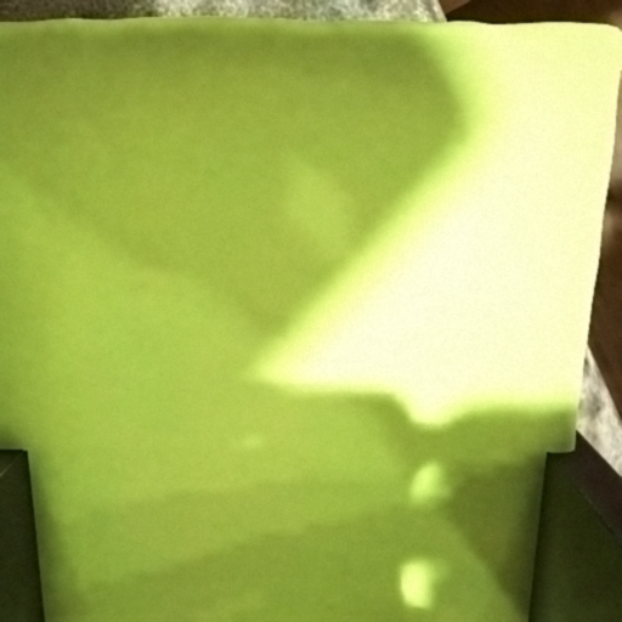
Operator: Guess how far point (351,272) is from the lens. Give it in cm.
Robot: The camera is 7.6 cm from point (351,272).
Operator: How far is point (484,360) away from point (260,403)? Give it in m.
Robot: Looks like 0.024 m.
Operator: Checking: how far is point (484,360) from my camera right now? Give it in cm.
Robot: 7.9 cm from the camera.
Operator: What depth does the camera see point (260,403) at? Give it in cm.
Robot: Depth: 8.0 cm.
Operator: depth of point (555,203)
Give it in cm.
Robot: Roughly 7.4 cm.
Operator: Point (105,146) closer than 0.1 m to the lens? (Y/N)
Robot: Y
